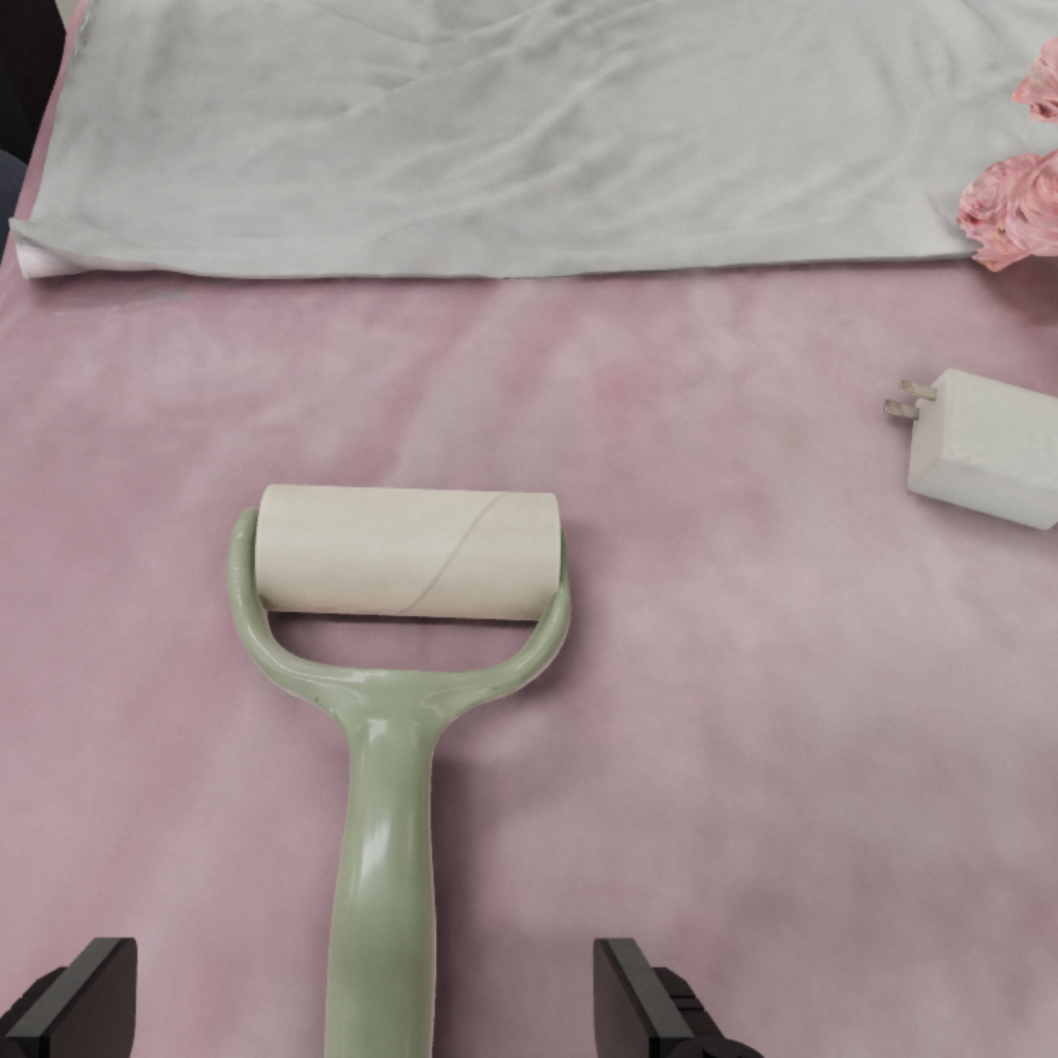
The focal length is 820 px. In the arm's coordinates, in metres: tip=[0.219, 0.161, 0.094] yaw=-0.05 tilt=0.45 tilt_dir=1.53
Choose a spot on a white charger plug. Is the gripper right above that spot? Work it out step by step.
White charger plug: pixel (1037, 434)
Going straight down, the gripper lands at: (378, 982)
Gap right in the picture: about 0.242 m
Gap up in the picture: about 0.179 m
Picture right, in the arm's axes = (cos(yaw), sin(yaw)) = (cos(-0.05), sin(-0.05)) = (0.999, -0.050)
Picture up, in the arm's axes = (-sin(yaw), cos(yaw)) = (0.050, 0.999)
Move = gap right * picture right + gap up * picture up = 0.242 * (0.999, -0.050) + 0.179 * (0.050, 0.999) = (0.251, 0.167) m
Target = tip + move = (0.219, 0.161) + (0.251, 0.167) = (0.470, 0.328) m
Length of the move = sqrt(0.251^2 + 0.167^2) = 0.301 m
Lined up (within 0.02 m)? 0.301 >= 0.02, so no
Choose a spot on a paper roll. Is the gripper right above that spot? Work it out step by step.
Paper roll: pixel (499, 562)
Going straight down, the gripper lands at: (378, 982)
Gap right in the picture: about 0.036 m
Gap up in the picture: about 0.117 m
Picture right, in the arm's axes = (cos(yaw), sin(yaw)) = (cos(-0.05), sin(-0.05)) = (0.999, -0.050)
Picture up, in the arm's axes = (-sin(yaw), cos(yaw)) = (0.050, 0.999)
Move = gap right * picture right + gap up * picture up = 0.036 * (0.999, -0.050) + 0.117 * (0.050, 0.999) = (0.042, 0.115) m
Target = tip + move = (0.219, 0.161) + (0.042, 0.115) = (0.261, 0.276) m
Length of the move = sqrt(0.042^2 + 0.115^2) = 0.122 m
Lined up (within 0.02 m)? 0.122 >= 0.02, so no
